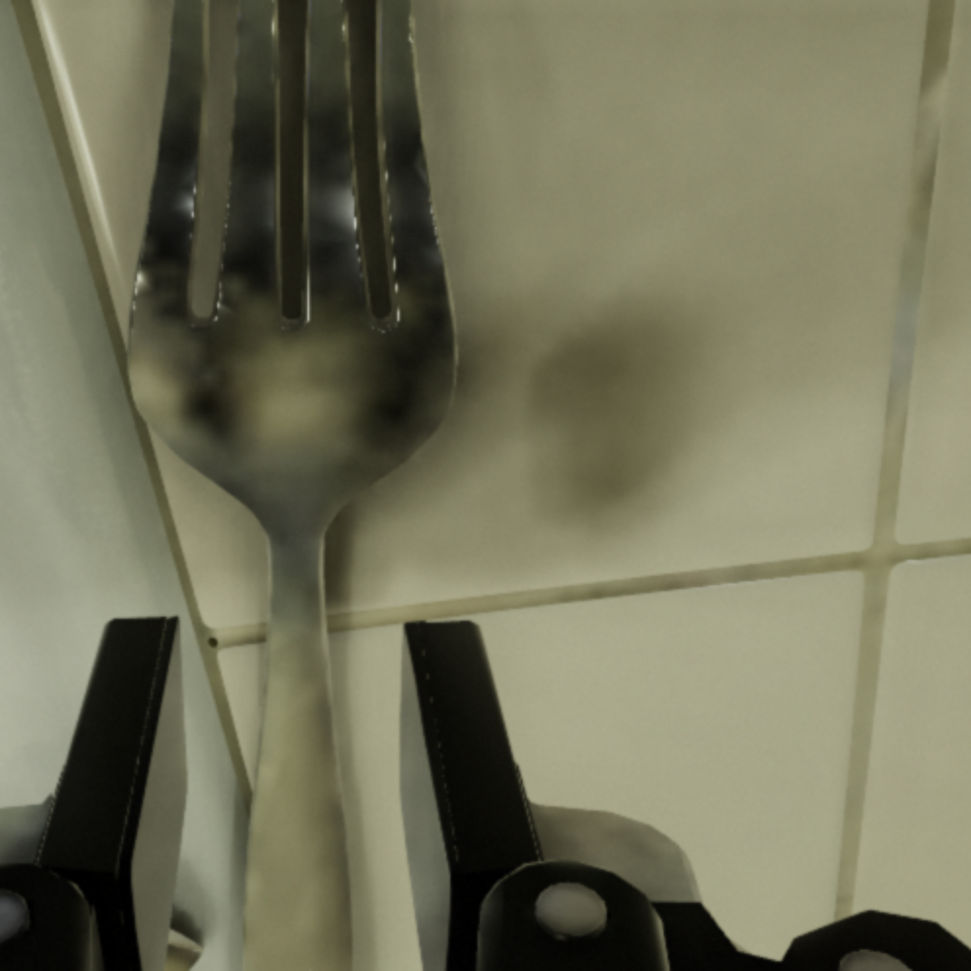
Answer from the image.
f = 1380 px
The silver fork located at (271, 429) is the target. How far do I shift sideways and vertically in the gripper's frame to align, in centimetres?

0.2 left / 2.6 up

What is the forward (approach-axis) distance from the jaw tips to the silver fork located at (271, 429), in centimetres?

0.6

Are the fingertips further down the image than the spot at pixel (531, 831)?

no

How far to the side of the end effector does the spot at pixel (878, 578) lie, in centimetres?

6.9 right

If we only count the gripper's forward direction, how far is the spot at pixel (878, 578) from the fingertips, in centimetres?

3.0

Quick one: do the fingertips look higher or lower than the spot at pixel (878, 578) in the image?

lower

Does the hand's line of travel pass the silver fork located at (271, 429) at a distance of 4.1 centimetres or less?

yes

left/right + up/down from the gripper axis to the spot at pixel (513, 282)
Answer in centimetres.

2.2 right / 3.5 up

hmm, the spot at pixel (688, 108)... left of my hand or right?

right

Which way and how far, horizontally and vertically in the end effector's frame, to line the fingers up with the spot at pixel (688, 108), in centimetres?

3.7 right / 5.3 up

